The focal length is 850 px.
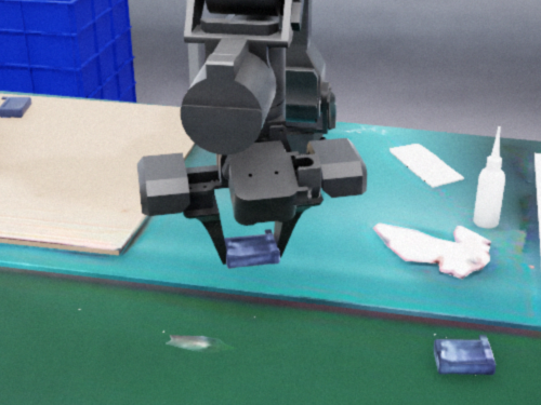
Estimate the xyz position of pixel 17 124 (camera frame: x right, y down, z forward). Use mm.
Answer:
(-341, -105, 1143)

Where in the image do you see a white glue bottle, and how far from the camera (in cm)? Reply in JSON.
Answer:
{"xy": [492, 202], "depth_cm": 89.4}

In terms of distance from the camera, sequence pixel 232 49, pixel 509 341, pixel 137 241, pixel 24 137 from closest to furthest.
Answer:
pixel 232 49, pixel 509 341, pixel 137 241, pixel 24 137

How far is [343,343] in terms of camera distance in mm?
750

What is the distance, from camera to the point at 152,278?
2.725ft

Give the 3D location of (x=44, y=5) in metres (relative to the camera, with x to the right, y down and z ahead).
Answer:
(-0.611, -0.534, 2.292)

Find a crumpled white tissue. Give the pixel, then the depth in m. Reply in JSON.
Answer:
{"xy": [447, 252], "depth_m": 0.854}

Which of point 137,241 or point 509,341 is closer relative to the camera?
point 509,341

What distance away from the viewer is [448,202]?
96.4cm

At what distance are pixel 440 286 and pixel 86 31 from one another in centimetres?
181.3

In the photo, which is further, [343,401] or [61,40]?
[61,40]

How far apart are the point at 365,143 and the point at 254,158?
47.9 centimetres

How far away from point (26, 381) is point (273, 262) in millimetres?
230

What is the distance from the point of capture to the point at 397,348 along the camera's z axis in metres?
0.74

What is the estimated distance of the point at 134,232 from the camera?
35.60 inches

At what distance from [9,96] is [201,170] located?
60.1 cm

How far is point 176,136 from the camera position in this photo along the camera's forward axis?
1108 millimetres

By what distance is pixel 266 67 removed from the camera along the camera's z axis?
0.60 metres

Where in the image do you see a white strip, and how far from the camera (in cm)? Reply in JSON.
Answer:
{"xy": [423, 164], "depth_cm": 104.4}

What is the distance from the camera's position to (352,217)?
0.93m
